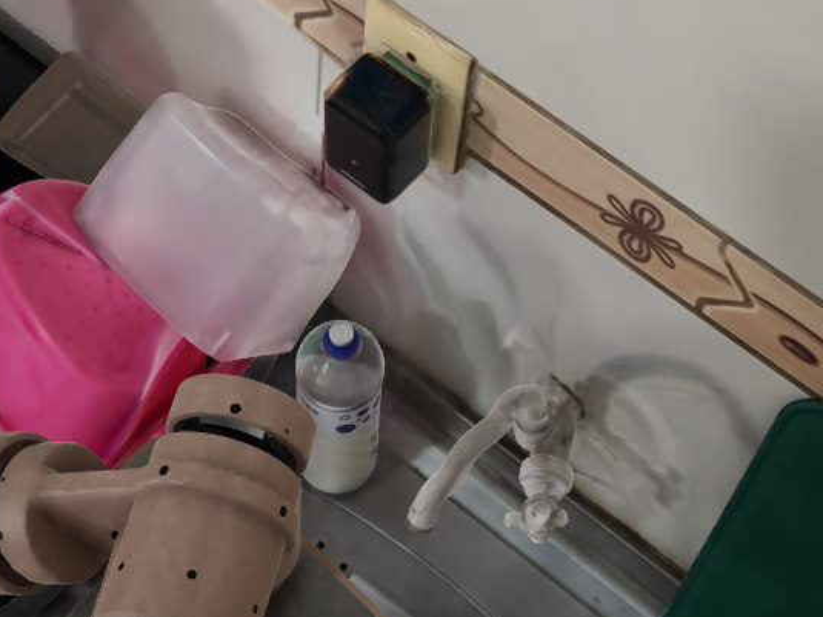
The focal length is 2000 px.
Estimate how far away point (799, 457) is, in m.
1.176
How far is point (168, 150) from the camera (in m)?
1.336
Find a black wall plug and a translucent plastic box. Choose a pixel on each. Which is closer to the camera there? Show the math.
Black wall plug: at (369, 125), depth ~ 115.7 cm
Translucent plastic box: at (209, 253), depth ~ 131.4 cm
Depths: 115.7 < 131.4
Closer to the camera: black wall plug
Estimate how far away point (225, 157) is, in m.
1.329
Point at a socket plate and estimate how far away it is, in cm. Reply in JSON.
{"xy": [428, 54], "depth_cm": 115.9}
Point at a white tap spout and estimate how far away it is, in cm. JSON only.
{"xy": [437, 486], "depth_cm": 114.9}
